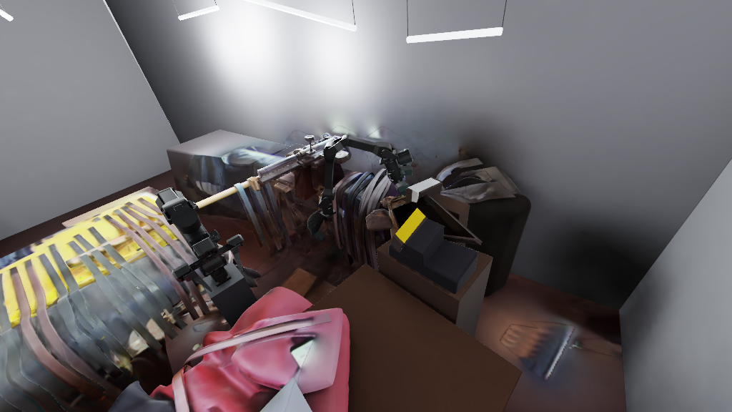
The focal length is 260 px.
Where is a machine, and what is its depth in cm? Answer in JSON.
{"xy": [308, 172], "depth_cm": 166.2}
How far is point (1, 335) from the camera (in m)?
0.96
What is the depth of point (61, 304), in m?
1.03
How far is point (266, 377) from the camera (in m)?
0.71
